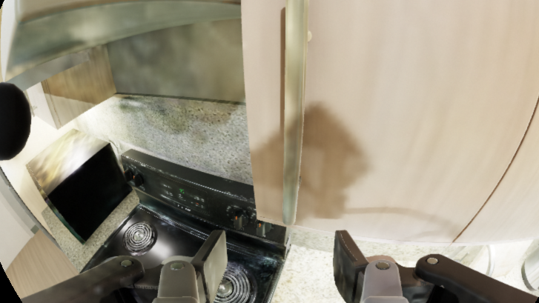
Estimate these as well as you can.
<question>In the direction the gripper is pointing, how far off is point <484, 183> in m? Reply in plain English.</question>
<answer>About 0.024 meters, forward only.</answer>
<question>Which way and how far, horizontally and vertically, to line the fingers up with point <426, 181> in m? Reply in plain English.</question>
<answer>0.128 meters to the right and 0.022 meters up in the end effector's frame.</answer>
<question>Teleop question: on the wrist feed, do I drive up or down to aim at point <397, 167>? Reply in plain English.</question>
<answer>It has to go up to point at point <397, 167>.</answer>
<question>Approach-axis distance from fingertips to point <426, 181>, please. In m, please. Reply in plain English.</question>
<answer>Around 0.044 meters to go.</answer>
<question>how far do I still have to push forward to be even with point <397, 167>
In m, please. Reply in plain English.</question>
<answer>About 0.047 meters along the axis.</answer>
